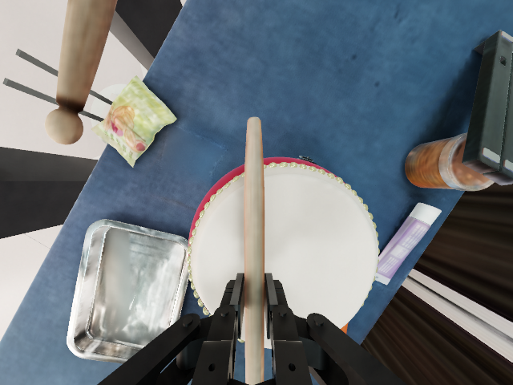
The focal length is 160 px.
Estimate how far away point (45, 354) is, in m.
0.29
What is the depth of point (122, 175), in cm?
26.9
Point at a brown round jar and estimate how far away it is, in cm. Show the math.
Pixel: (426, 176)
Endpoints: (429, 142), (429, 187)
Size in pixels = 187 - 142 = 45 px
Physical size ≈ 7.4 cm
Distance from the camera = focal length · physical size / size in pixels = 160 · 7.4 / 45 = 26.3 cm
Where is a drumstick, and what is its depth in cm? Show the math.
Pixel: (250, 301)
Endpoints: (244, 251), (264, 251)
Size in pixels = 264 - 244 = 20 px
Physical size ≈ 1.4 cm
Distance from the camera = focal length · physical size / size in pixels = 160 · 1.4 / 20 = 11.2 cm
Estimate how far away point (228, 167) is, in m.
0.27
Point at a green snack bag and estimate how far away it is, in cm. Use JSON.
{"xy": [132, 117], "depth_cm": 23.6}
